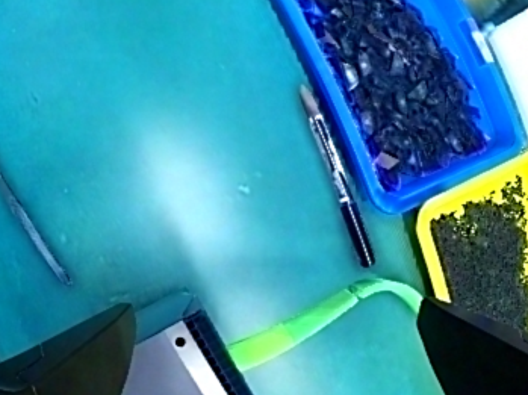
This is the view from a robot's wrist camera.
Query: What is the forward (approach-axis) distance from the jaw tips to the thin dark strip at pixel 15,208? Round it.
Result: about 6in
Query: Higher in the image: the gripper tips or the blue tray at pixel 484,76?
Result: the blue tray at pixel 484,76
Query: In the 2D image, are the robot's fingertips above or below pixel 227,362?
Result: above
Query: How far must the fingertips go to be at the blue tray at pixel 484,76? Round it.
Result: about 13in
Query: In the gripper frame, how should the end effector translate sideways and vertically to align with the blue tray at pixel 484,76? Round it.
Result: right: 8in and up: 4in
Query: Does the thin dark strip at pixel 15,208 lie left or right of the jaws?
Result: left
